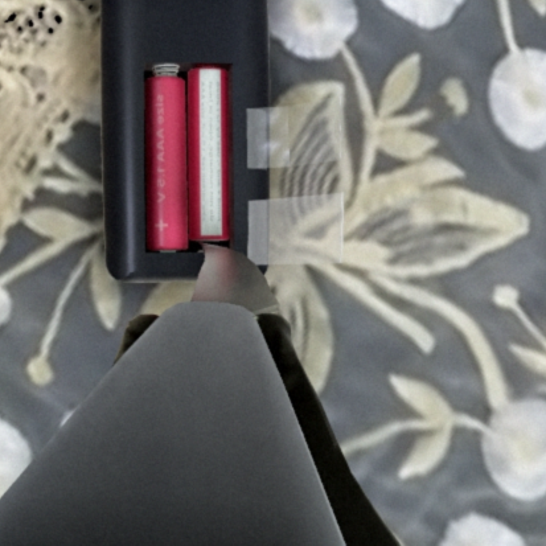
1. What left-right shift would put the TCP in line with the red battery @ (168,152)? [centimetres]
The sideways correction needed to align the end effector with the red battery @ (168,152) is 1.2 cm to the left.
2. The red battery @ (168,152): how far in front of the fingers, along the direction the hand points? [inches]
The red battery @ (168,152) lies ahead of the gripper tips, along the gripper axis, by 4.1 in.
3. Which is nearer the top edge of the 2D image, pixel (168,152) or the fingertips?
Pixel (168,152) is nearer the top of the 2D image than the fingertips.
